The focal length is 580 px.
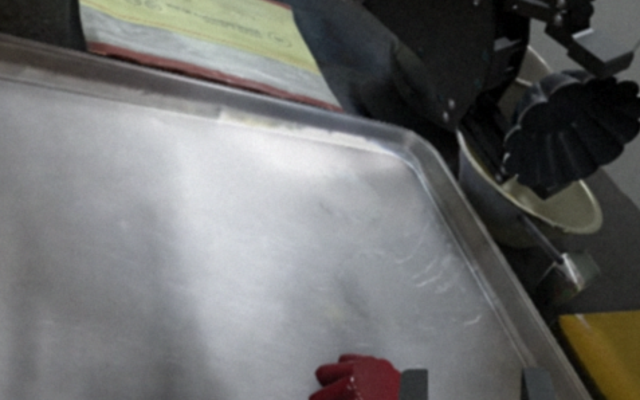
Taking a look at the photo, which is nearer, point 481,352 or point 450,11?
point 450,11

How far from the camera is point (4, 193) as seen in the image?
0.37 m

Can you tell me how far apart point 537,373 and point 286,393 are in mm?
200

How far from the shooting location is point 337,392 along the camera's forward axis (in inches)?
13.07

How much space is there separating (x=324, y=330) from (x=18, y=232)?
0.17m

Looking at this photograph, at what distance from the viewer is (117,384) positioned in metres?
0.31

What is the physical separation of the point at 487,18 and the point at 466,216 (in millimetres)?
309

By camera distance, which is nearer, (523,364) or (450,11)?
(450,11)

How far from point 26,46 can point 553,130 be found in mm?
358

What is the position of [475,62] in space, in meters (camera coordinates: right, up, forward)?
(0.071, 0.062, 0.248)

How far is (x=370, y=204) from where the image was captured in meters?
0.50

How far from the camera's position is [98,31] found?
507 mm

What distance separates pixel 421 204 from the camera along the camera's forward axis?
53.6 centimetres

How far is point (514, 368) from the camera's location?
42.1 centimetres

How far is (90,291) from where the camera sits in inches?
13.50

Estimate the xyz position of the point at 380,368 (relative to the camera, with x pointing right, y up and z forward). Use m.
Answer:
(0.039, -0.098, 0.346)

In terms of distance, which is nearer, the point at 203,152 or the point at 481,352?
the point at 481,352
